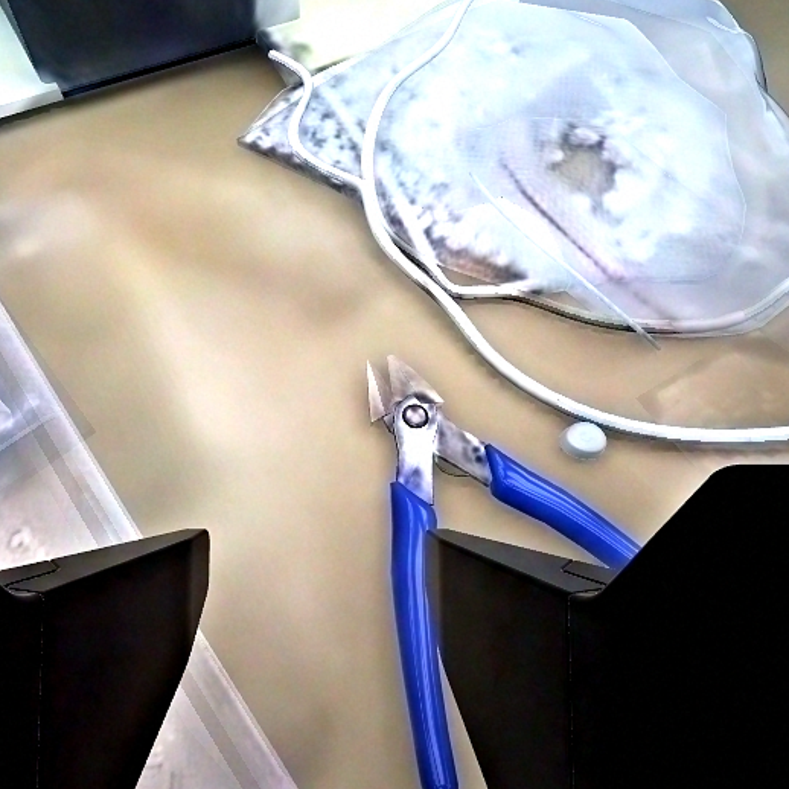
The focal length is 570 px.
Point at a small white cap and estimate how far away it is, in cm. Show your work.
Position in the image: (582, 444)
Edges: (559, 440), (605, 440)
Size in the image = 605 - 559 = 46 px
Physical size ≈ 1.6 cm
Distance = focal length × physical size / size in the image = 570 × 1.6 / 46 = 19.8 cm
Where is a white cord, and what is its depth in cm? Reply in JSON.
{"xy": [444, 294], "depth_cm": 24.4}
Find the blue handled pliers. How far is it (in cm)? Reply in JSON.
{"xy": [578, 523], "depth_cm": 18.8}
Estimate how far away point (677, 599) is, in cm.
3.9
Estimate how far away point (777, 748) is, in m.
0.033
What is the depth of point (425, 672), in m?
0.161
